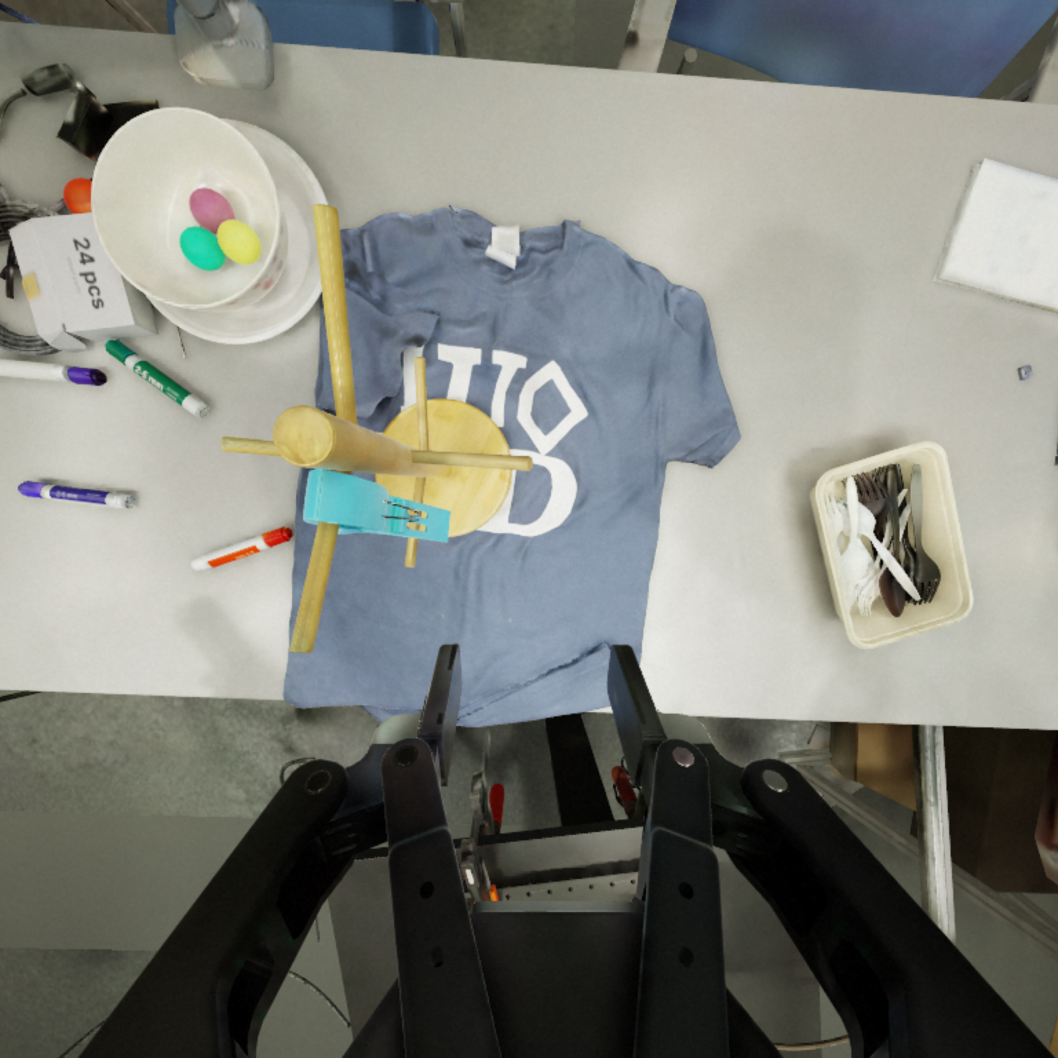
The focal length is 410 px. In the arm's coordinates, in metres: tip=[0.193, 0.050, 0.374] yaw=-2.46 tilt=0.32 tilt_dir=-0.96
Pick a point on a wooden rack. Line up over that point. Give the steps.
Wooden rack: pixel (422, 448)
Spot straight below the gripper: (514, 534)
Gap right in the picture ≈ -0.085 m
Gap up in the picture ≈ 0.094 m
Picture right, in the arm's axes = (cos(yaw), sin(yaw)) = (cos(-2.46), sin(-2.46)) = (-0.777, -0.630)
Picture up, in the arm's axes = (-sin(yaw), cos(yaw)) = (0.630, -0.777)
Move = gap right × picture right + gap up × picture up = -0.085 × (-0.777, -0.630) + 0.094 × (0.630, -0.777) = (0.125, -0.019) m
Target = tip + move = (0.193, 0.050) + (0.125, -0.019) = (0.318, 0.031) m
Length of the move = √(0.125² + (-0.019)²) = 0.126 m
Lined up to begin with (within 0.02 m)? 0.126 ≥ 0.02, so no
